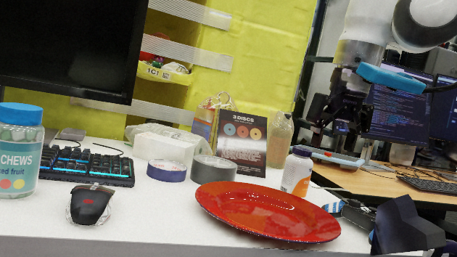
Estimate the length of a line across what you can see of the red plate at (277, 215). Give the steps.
Physical size ≈ 25.6 cm
Edges: (195, 194), (341, 230)
Size in pixels = sqrt((341 - 195)^2 + (230 - 194)^2) = 150 px
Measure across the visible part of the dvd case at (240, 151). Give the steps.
Physical size ≈ 17.0 cm
Edges: (239, 174), (244, 113)
Size in pixels = sqrt((244 - 239)^2 + (174 - 113)^2) = 61 px
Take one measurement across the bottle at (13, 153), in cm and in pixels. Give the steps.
Physical size ≈ 14.1 cm
Edges: (7, 199), (21, 103)
Size in pixels = sqrt((21 - 7)^2 + (199 - 103)^2) = 97 px
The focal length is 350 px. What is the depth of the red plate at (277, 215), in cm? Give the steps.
Depth = focal length * physical size / size in pixels = 350 * 25.6 / 150 = 59.7 cm
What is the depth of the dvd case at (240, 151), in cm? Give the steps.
Depth = focal length * physical size / size in pixels = 350 * 17.0 / 61 = 97.5 cm
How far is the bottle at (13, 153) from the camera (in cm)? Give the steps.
Depth = focal length * physical size / size in pixels = 350 * 14.1 / 97 = 50.9 cm
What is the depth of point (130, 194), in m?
0.622
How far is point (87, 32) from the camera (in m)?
0.802
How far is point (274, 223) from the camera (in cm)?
60.9
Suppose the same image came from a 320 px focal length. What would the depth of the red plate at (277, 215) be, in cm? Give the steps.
Depth = focal length * physical size / size in pixels = 320 * 25.6 / 150 = 54.6 cm
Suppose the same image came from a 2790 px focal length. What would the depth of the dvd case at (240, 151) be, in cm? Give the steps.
Depth = focal length * physical size / size in pixels = 2790 * 17.0 / 61 = 777.5 cm
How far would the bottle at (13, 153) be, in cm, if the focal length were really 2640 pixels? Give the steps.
Depth = focal length * physical size / size in pixels = 2640 * 14.1 / 97 = 383.8 cm
